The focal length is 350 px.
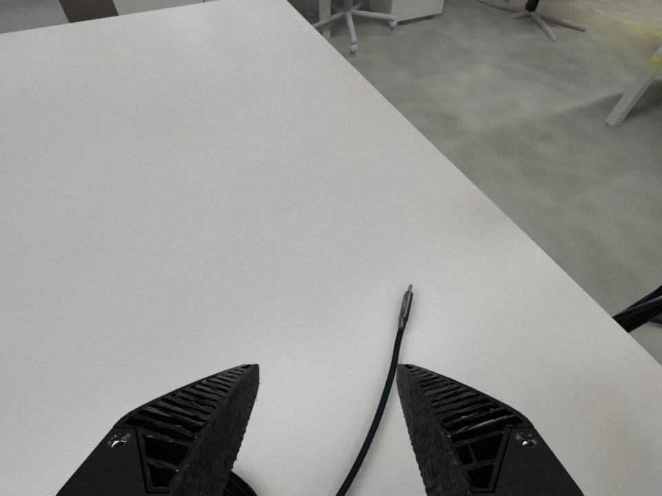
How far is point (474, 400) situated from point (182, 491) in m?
0.082

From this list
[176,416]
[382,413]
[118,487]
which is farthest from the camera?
[382,413]

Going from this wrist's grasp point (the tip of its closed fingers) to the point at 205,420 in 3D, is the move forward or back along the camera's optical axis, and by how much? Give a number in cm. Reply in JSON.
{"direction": "back", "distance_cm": 5.0}

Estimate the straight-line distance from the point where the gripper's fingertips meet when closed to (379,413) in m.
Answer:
0.107

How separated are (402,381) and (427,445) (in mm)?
32

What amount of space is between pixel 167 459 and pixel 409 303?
0.699ft

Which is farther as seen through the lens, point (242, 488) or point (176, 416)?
point (242, 488)

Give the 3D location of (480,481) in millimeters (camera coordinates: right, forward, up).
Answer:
(35, 81, -56)

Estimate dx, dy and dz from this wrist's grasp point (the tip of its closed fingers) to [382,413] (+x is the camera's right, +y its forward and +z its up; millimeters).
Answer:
(35, 83, -60)

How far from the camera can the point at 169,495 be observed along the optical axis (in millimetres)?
74

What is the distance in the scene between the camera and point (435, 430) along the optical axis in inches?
3.69

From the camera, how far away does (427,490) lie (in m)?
0.101

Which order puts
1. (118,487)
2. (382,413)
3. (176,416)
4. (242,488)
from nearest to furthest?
(118,487) < (176,416) < (242,488) < (382,413)

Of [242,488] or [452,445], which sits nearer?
[452,445]

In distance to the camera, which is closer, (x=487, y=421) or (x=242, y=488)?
(x=487, y=421)

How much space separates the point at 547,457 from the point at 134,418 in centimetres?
10.8

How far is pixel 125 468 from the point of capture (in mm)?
81

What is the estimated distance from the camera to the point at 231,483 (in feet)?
0.666

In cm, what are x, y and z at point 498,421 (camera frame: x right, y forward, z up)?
(4.6, 9.5, -4.9)

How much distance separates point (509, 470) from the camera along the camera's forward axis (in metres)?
0.079

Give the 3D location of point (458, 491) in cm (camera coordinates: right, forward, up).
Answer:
(2.9, 7.8, -5.6)

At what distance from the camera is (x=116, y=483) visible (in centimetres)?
7.7

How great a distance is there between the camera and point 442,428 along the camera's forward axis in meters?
0.092

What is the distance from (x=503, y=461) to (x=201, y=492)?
0.245 feet

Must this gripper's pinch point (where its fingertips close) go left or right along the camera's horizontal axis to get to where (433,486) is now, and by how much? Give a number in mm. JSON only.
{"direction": "right", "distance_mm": 29}

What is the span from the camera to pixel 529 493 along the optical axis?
2.87 inches
